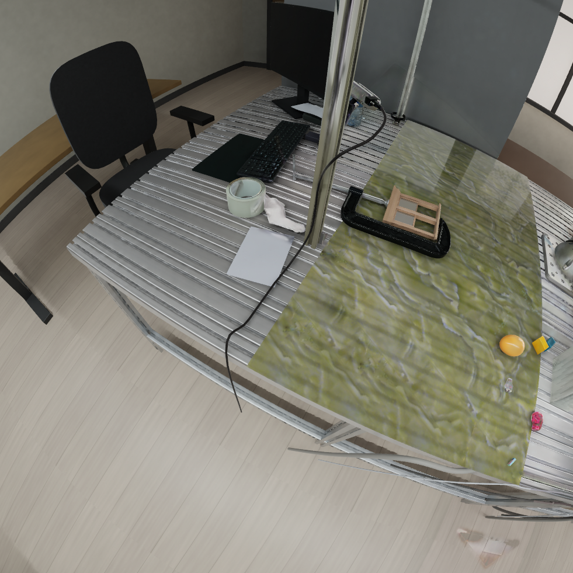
Q: For the log: distance between the wooden sliding window at (404,213) and the crumpled tissue at (277,216) (metres)? Number only.
A: 0.337
Q: How far is pixel (489,532) located from the note paper at (261,248) (metres)? Number only.
A: 1.558
Q: how much farther is pixel (121,466) compared to the note paper at (261,248)
(in metres) Number only.
A: 0.325
Q: So how far away from us is pixel (302,319) in this picture (metres)? Number only.
A: 0.584
Q: the black keyboard at (275,147) further from lens than the wooden sliding window at (404,213)
(yes/no)
A: yes
Q: Hey, which is nearer the camera, pixel (111,405) or the crumpled tissue at (277,216)?
A: crumpled tissue at (277,216)
Q: Pixel (160,465) and pixel (131,295): which of them is farther from the lens?
A: pixel (160,465)
